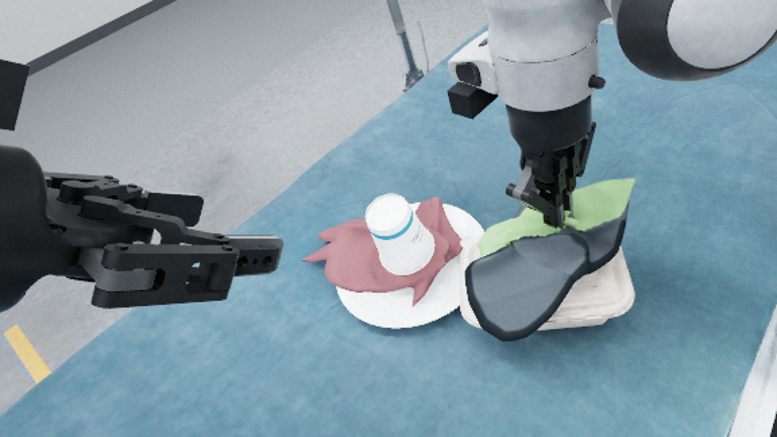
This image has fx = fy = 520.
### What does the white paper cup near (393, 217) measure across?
5.7 cm

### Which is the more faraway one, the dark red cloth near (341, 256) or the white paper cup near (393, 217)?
the dark red cloth

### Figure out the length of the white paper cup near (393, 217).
10.3 cm

